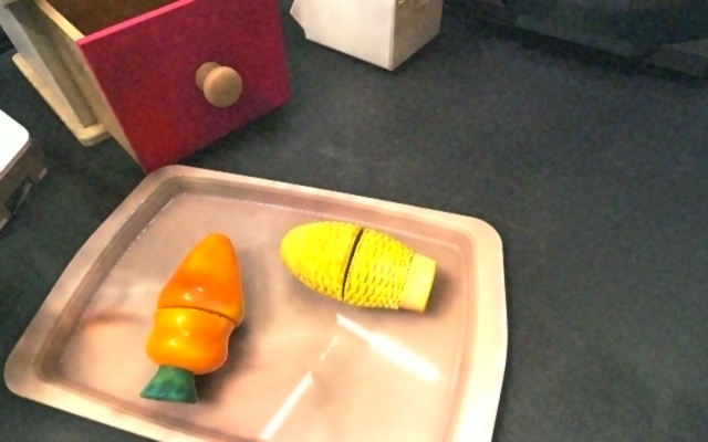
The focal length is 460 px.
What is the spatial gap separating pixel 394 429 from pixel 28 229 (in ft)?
0.796

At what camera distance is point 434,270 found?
0.697 ft

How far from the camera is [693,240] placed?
0.257m

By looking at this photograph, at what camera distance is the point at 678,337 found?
0.221 meters

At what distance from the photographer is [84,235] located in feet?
0.894

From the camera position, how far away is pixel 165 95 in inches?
10.37

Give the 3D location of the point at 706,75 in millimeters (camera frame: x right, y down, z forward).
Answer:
(273, -113, 358)

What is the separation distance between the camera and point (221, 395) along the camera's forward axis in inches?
8.18

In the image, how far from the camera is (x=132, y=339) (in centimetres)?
22.6

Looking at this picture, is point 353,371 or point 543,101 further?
point 543,101

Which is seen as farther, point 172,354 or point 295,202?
point 295,202

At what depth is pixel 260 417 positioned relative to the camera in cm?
20.1

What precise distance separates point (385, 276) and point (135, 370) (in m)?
0.125

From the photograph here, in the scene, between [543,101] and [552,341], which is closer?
[552,341]

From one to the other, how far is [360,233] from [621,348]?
135 millimetres

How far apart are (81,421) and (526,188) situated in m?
0.265

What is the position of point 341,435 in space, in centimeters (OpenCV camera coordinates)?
(-0.5, 9.1, 19.5)
